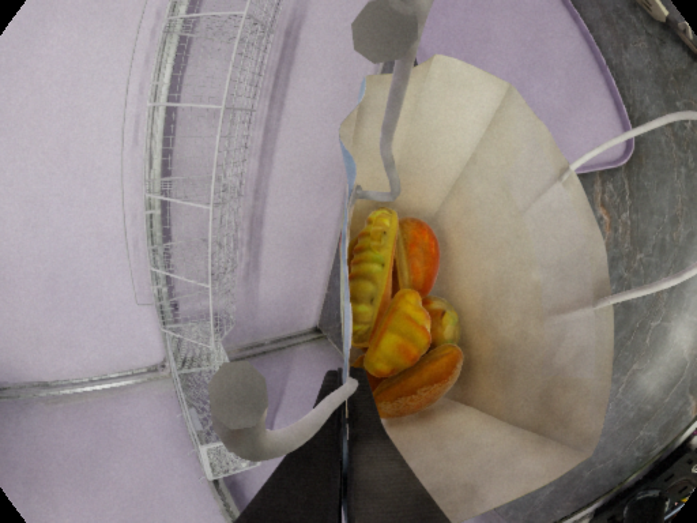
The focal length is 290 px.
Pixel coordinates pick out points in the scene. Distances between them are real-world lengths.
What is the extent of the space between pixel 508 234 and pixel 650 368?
0.277m

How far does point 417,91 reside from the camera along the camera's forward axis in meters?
0.162

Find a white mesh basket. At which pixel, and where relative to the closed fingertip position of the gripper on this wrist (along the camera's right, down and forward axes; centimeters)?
(240,465), offset (-17.9, 29.5, 27.0)

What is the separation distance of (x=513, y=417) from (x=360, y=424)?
0.475 ft

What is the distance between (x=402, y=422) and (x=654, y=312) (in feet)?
1.018

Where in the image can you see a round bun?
[419,263]

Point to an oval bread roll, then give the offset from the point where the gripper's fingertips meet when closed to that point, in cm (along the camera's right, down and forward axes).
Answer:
[432, 382], offset (7.7, 6.3, 13.5)

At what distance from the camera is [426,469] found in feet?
0.403

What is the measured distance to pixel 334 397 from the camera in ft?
0.212

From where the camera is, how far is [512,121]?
147 mm

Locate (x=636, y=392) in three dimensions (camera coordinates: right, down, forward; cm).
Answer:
(35.0, 16.0, 19.2)

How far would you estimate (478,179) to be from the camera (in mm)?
209

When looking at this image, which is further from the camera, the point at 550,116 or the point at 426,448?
the point at 550,116

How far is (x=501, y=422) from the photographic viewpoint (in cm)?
15.6

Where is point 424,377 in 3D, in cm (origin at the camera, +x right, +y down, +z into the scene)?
(6.7, 10.3, 23.4)

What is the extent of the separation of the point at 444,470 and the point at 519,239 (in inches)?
6.04

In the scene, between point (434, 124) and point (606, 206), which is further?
point (606, 206)

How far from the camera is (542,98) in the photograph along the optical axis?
259 millimetres

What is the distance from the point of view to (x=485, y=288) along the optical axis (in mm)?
228

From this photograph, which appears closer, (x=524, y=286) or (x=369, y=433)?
(x=369, y=433)
